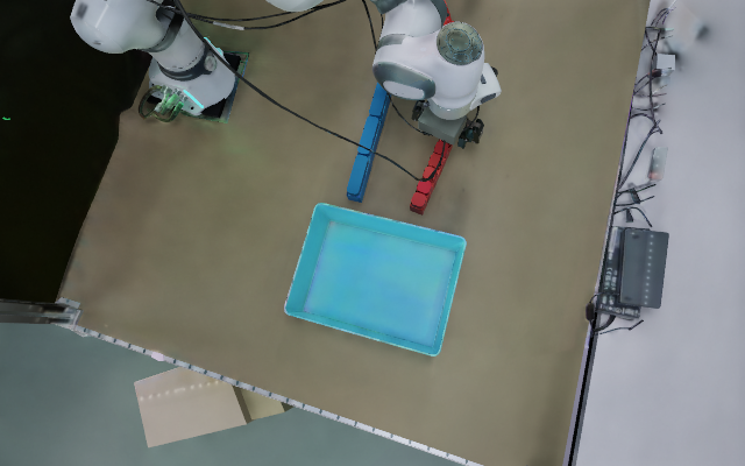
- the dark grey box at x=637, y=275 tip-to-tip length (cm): 16.3
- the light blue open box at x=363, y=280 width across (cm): 33.3
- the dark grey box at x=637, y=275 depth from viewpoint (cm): 96.5
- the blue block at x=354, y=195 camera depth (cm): 102.4
